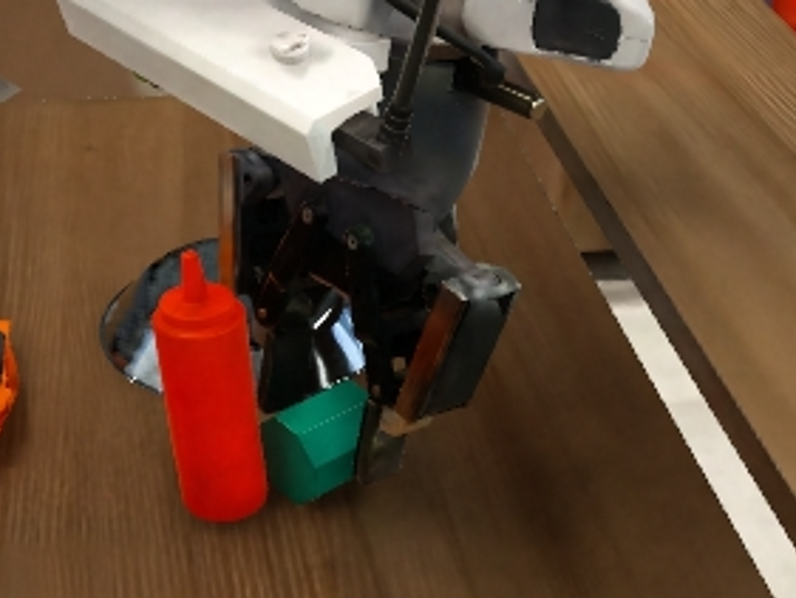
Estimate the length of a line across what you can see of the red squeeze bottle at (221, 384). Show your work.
Actual size: about 3.4 cm
Edges: (164, 391), (254, 380)
Apparent size = sqrt((254 - 164)^2 + (391 - 380)^2) = 91 px
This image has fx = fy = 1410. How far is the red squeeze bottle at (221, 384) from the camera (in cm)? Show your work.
Distance = focal length * actual size / apparent size = 1410 * 3.4 / 91 = 52.7 cm
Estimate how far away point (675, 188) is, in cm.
54.4
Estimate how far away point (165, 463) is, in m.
0.592
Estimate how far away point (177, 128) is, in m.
0.843
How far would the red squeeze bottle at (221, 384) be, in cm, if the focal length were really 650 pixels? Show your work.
Distance = focal length * actual size / apparent size = 650 * 3.4 / 91 = 24.3 cm
